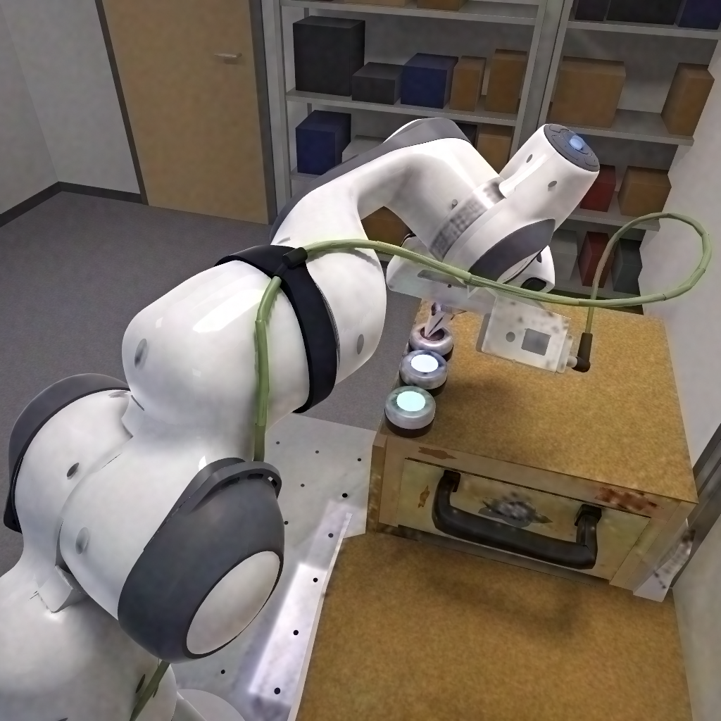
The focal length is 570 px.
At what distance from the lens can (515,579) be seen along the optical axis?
0.857 metres

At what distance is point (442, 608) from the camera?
0.820 meters

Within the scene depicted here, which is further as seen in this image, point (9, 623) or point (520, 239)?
point (520, 239)

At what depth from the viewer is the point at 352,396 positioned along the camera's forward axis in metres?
2.602

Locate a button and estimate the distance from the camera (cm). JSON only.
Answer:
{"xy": [412, 414], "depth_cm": 75.6}

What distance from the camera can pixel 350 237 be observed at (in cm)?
40.6

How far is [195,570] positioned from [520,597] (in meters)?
0.672

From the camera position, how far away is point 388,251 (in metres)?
0.401

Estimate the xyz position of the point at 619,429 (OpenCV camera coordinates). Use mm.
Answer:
(359, 96, 790)

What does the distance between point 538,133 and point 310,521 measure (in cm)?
85.9

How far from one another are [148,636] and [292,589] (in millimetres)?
792

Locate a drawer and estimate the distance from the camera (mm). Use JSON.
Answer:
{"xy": [484, 498], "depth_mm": 810}

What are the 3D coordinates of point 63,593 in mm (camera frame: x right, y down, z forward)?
(-176, 138, 338)

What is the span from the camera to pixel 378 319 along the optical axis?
399 millimetres

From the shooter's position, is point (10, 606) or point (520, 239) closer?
point (10, 606)

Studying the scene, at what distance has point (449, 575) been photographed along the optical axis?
2.821 feet

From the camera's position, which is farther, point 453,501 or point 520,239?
point 453,501

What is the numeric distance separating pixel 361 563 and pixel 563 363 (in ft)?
1.468

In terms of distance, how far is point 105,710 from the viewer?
1.182ft
